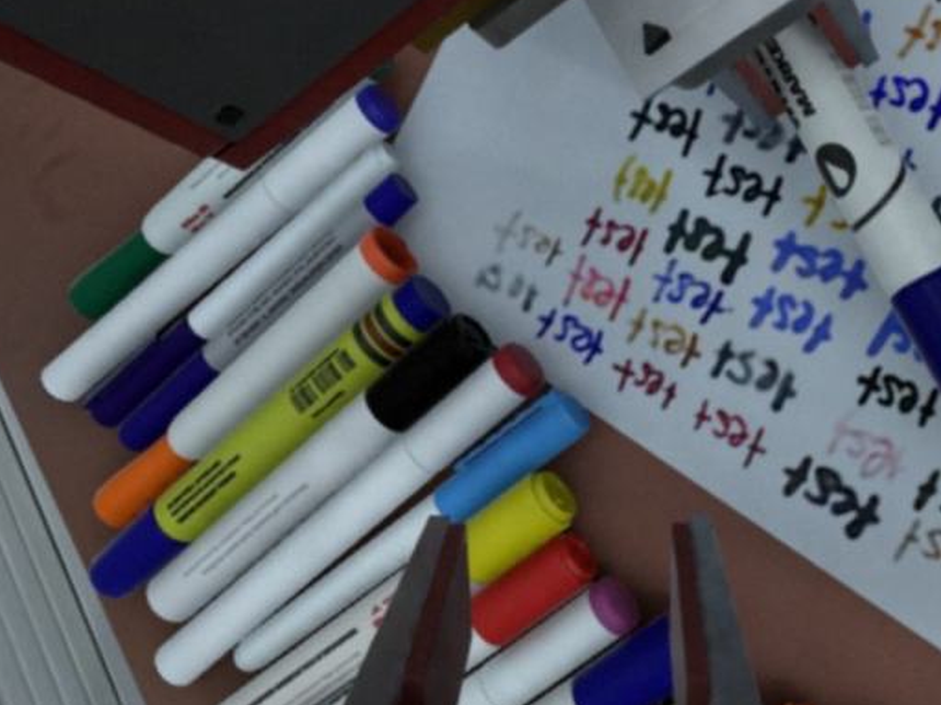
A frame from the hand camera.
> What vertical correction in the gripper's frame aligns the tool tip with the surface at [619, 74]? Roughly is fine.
up 3 inches
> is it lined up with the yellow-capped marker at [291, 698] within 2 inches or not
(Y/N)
N
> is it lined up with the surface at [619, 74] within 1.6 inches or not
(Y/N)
N
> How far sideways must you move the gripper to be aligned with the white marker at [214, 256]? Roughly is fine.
left 4 inches
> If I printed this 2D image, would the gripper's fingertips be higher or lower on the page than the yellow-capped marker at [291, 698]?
higher
